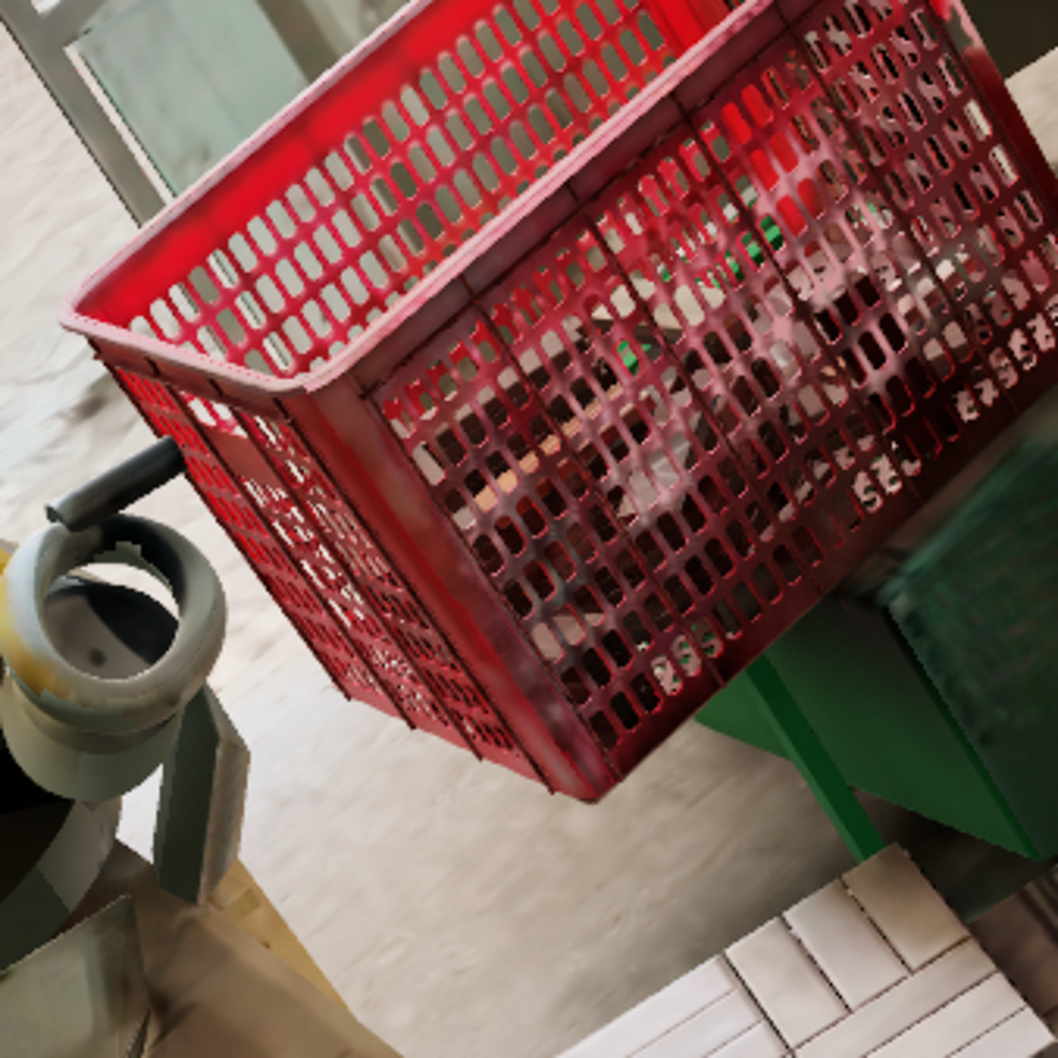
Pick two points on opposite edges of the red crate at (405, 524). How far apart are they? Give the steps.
Real size ≈ 67.2 cm
Edge pixels: (272, 597), (966, 13)
Size in pixels = √((966 − 272)² + (597 − 13)²) = 907 px
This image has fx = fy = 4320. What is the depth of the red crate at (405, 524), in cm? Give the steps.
Distance from the camera = focal length × real size / size in pixels = 4320 × 67.2 / 907 = 320.1 cm
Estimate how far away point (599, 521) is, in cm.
314.0
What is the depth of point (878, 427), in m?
3.09
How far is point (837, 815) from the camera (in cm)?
320.6
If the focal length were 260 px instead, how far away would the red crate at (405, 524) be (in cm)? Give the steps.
Distance from the camera = focal length × real size / size in pixels = 260 × 67.2 / 907 = 19.3 cm
